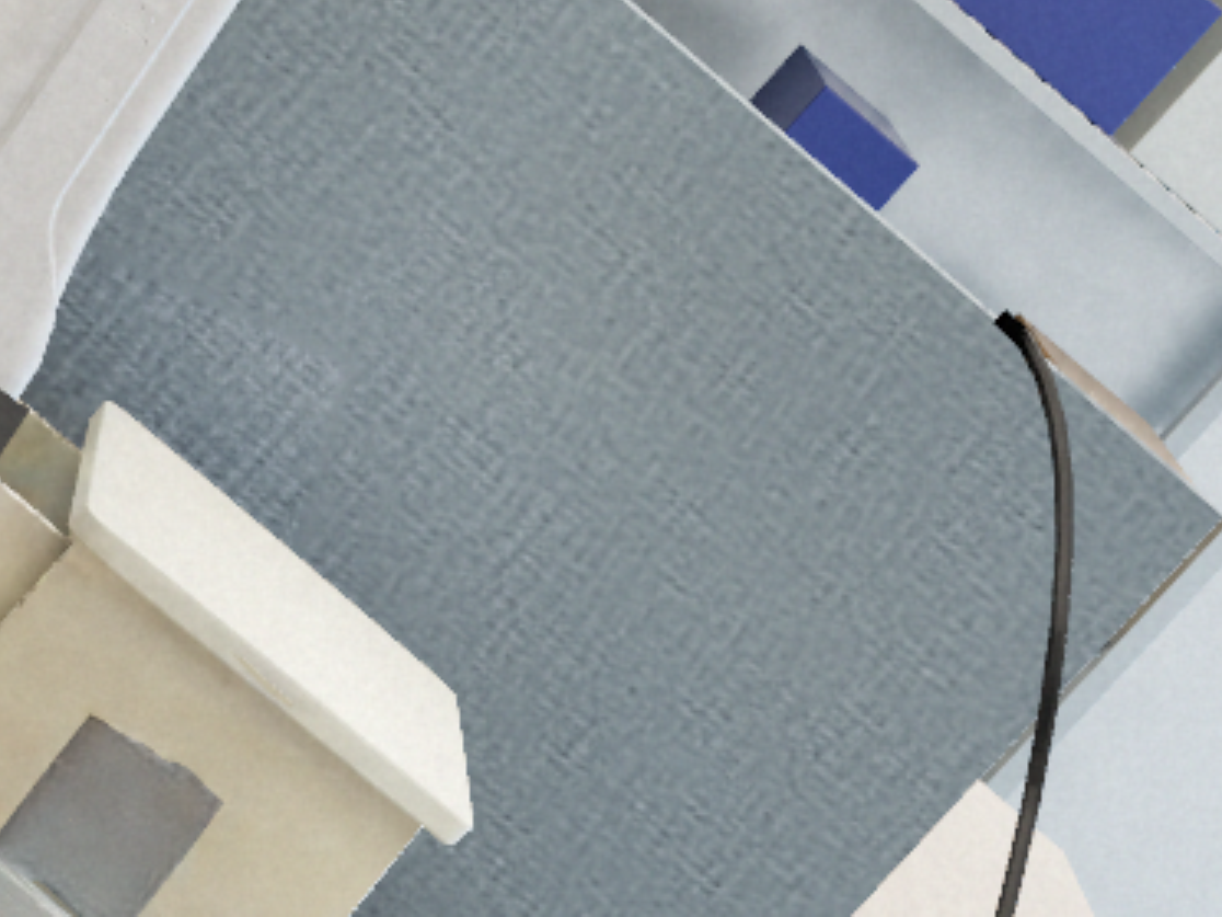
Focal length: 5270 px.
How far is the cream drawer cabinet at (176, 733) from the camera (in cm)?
158.2
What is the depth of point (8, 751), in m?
1.566
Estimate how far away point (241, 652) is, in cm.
154.8
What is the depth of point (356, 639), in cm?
165.9
